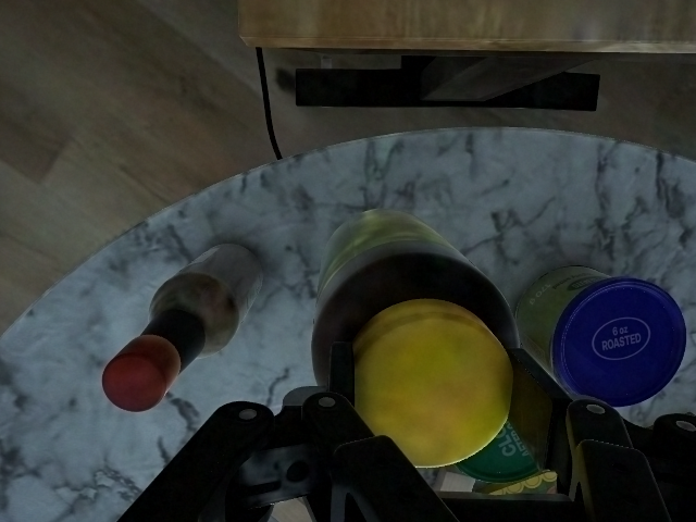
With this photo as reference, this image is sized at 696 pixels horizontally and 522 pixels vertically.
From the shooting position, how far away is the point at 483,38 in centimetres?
35.4

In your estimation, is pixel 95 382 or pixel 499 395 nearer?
pixel 499 395

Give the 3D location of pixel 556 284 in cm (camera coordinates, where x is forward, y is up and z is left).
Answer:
(34.2, -1.7, -14.9)

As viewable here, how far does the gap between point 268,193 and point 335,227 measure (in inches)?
2.18

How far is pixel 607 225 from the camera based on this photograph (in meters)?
0.36

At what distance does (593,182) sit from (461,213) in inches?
3.93

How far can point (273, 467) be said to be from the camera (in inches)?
4.24

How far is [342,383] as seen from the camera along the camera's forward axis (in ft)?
0.42

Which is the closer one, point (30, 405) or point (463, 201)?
point (463, 201)

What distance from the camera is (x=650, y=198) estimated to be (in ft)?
1.17

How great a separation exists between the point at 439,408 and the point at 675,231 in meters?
0.31

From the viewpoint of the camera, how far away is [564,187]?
353 millimetres

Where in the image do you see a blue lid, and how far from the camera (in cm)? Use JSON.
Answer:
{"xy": [610, 337], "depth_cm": 30.8}

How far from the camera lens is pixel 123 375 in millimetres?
183

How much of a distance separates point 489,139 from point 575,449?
0.917 ft

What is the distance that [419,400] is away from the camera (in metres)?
0.15

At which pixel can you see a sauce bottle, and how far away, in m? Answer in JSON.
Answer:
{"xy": [197, 318], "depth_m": 0.233}

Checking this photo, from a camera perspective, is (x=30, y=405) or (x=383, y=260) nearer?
(x=383, y=260)

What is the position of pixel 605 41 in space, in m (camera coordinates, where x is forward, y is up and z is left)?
(0.359, 0.165, -0.194)
